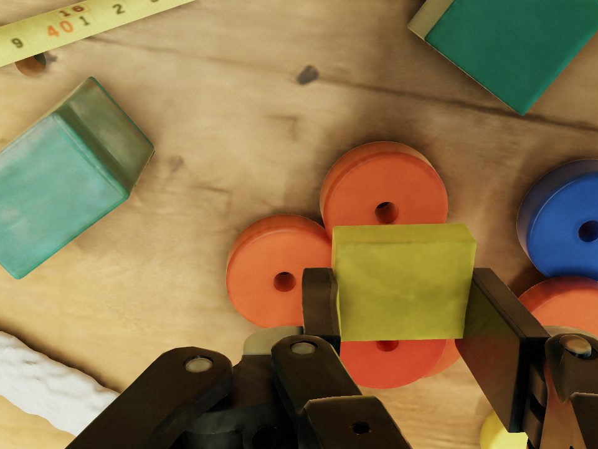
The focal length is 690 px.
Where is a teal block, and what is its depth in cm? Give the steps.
Location: (96, 171)
Edges: (15, 137), (89, 227)
Span in the image = sqrt((89 - 15)^2 + (227 - 137)^2) = 117 px
Real span ≈ 2.8 cm
Distance = focal length * real span / span in the image = 690 * 2.8 / 117 = 16.5 cm
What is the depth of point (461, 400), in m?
0.242
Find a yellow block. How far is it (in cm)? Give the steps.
Location: (413, 285)
Edges: (403, 224), (405, 339)
Span in the image = sqrt((405 - 403)^2 + (339 - 224)^2) = 115 px
Real span ≈ 2.8 cm
Distance = focal length * real span / span in the image = 690 * 2.8 / 115 = 16.8 cm
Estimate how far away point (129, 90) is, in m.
0.196
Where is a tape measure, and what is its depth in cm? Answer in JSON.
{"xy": [57, 30], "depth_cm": 18.5}
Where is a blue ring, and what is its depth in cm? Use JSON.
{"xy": [564, 229], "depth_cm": 20.5}
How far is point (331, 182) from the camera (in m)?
0.200
